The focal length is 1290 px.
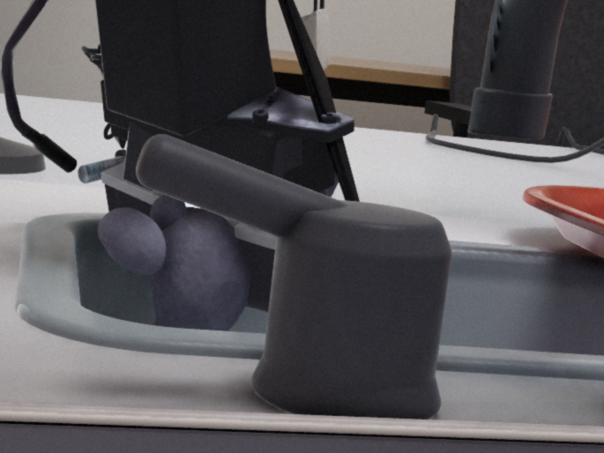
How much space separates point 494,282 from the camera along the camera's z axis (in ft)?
1.62

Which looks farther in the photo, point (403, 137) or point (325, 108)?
point (403, 137)

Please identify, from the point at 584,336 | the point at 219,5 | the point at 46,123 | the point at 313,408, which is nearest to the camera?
the point at 313,408

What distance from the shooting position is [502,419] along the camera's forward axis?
0.28m

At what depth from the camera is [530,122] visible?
383 millimetres

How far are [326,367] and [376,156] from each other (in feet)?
2.03

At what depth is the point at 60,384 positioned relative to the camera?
0.888 feet

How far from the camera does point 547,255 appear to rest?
1.637 feet

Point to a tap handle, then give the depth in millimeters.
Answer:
(370, 269), 261 millimeters

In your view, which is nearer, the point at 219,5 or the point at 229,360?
the point at 229,360

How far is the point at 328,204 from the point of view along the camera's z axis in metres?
0.27

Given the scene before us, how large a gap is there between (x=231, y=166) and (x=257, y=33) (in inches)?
4.96

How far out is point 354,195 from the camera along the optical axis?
374mm

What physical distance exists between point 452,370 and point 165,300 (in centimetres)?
10.6

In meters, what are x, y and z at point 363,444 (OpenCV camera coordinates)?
(0.012, 0.044, 0.260)

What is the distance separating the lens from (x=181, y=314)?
38.8cm

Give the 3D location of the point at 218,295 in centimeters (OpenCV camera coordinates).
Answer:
(-2.5, 2.1, 38.9)

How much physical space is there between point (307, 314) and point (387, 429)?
2.9cm
